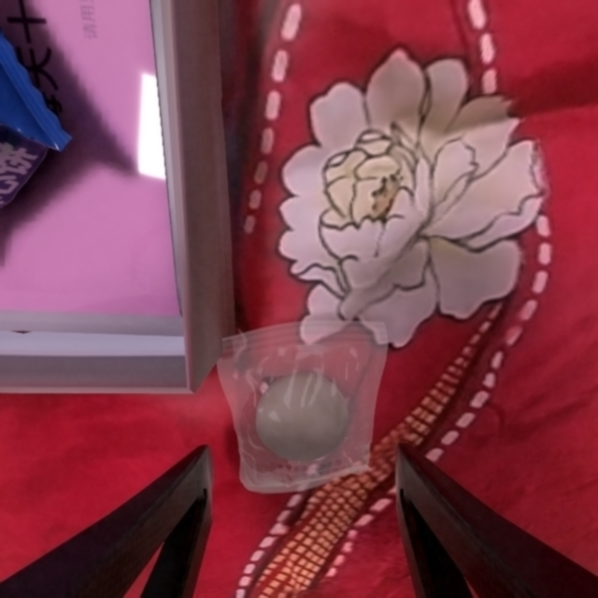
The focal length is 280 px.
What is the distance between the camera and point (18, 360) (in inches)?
3.47

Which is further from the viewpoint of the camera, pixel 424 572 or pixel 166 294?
pixel 166 294

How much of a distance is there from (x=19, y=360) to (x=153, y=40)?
103 mm

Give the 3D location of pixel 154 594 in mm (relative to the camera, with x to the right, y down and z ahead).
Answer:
(-34, 70, 66)

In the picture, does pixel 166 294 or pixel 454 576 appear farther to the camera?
pixel 166 294

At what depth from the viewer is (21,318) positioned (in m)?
0.10

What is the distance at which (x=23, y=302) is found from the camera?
0.328 feet

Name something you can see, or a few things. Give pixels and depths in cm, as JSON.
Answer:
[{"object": "shallow rectangular box", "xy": [96, 368], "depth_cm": 8.3}, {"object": "clear candy sachet", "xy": [285, 396], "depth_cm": 8.8}]

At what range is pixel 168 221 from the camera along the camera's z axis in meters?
0.09

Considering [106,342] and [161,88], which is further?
[106,342]

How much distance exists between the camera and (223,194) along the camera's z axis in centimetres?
9.1

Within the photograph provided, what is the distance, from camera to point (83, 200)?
89 mm

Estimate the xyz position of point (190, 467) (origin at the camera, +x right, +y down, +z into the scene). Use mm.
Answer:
(-29, 45, 75)

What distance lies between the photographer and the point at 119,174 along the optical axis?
0.09 m

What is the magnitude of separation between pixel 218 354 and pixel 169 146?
0.07 meters

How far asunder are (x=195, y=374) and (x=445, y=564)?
78mm

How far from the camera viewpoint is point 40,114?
2.64 inches

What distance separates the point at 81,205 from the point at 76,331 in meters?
0.05
